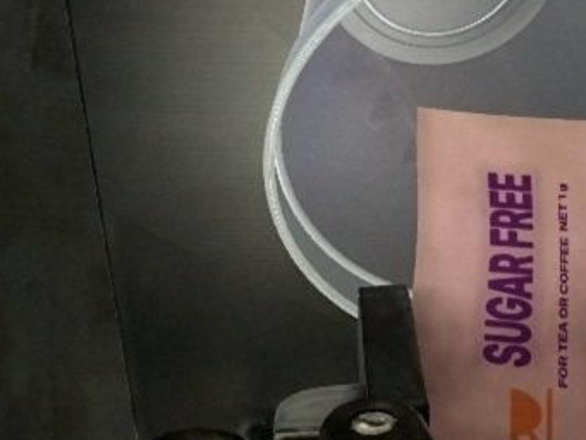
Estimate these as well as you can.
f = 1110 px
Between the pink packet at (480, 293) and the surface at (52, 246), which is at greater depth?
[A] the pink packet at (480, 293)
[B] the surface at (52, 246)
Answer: [B]
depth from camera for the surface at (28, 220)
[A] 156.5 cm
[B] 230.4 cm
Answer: [A]
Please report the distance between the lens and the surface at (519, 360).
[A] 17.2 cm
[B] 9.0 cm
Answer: [A]
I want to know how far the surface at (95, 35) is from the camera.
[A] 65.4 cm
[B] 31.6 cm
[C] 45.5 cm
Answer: [B]
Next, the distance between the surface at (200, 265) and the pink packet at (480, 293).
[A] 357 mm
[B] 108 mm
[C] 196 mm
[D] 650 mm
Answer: [C]
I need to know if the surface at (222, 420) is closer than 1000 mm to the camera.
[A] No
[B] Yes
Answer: [B]
